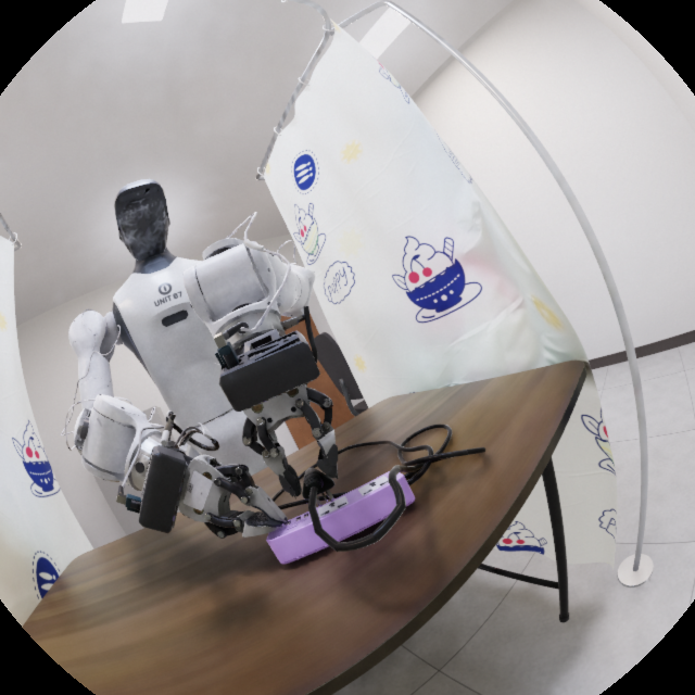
nearer the camera, the black power cord at 426,460 or the spot at 642,406: The black power cord at 426,460.
farther of the spot at 272,422 and the spot at 361,456: The spot at 361,456.
Euclidean the black power cord at 426,460–the spot at 433,599: 0.163 meters.
the spot at 433,599 camera range: 0.144 meters.
depth to the spot at 513,444: 0.293 meters.
